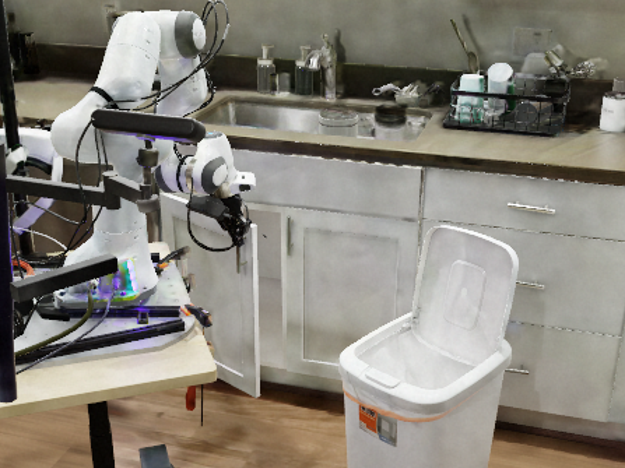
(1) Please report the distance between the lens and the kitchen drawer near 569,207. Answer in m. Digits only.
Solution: 2.25
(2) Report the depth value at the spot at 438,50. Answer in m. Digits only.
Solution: 2.84
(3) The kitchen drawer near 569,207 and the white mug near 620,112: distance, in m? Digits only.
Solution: 0.43
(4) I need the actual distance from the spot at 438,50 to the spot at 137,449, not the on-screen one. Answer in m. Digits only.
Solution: 1.65
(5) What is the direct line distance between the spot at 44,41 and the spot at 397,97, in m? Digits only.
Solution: 1.47
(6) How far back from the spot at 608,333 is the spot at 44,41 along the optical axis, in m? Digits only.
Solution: 0.95
